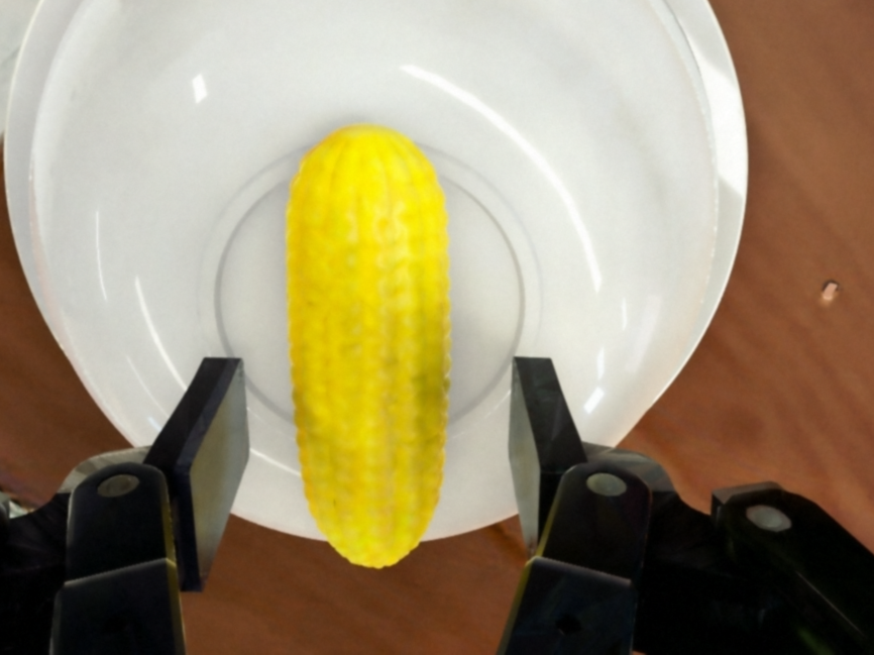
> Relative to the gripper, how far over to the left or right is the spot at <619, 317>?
right by 5.0 centimeters
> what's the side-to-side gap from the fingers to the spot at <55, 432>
left by 10.7 centimeters
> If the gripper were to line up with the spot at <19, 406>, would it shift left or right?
left
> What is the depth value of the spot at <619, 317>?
17.4 centimeters
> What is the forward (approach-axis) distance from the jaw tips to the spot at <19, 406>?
8.7 centimeters
